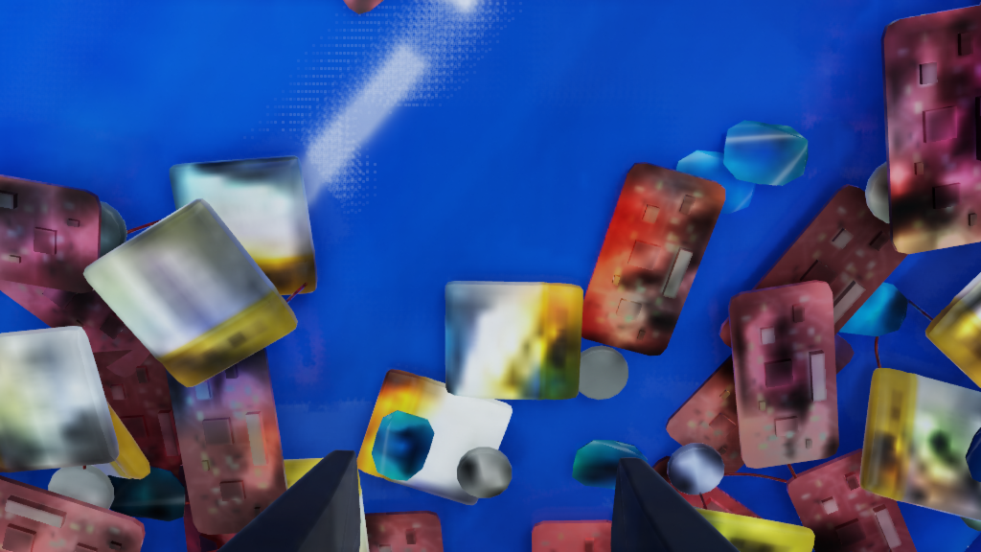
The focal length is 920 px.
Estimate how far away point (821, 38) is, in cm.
14.4
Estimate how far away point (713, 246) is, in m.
0.16
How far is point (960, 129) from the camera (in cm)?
12.8
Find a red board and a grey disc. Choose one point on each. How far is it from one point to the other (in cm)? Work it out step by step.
Red board: at (621, 284), depth ≈ 15.7 cm
Grey disc: at (604, 381), depth ≈ 16.3 cm
Difference across the image ≈ 1.8 cm
Depth difference = 16.3 - 15.7 = 0.6 cm
Total distance = √(difference across the image² + depth difference²) = √(1.8² + 0.6²) = 1.9 cm
